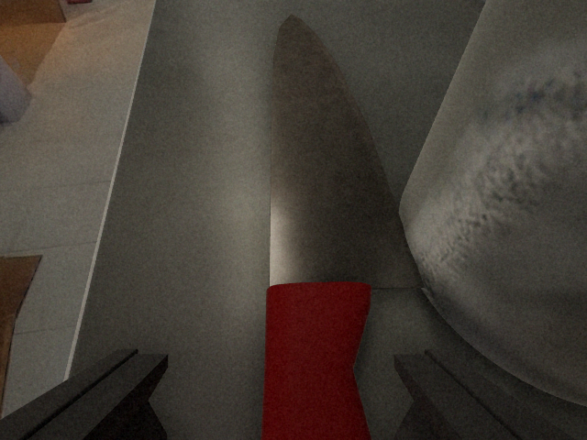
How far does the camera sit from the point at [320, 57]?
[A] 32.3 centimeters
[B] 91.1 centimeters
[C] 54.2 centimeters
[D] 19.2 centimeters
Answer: [D] 19.2 centimeters
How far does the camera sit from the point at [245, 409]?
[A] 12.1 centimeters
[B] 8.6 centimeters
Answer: [B] 8.6 centimeters
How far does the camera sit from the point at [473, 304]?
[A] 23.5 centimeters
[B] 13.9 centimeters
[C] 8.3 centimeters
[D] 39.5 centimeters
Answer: [C] 8.3 centimeters
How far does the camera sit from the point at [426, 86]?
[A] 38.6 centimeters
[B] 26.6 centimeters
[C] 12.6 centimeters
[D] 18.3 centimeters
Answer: [D] 18.3 centimeters
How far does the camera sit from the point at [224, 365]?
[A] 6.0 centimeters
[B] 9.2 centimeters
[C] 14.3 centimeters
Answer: [B] 9.2 centimeters
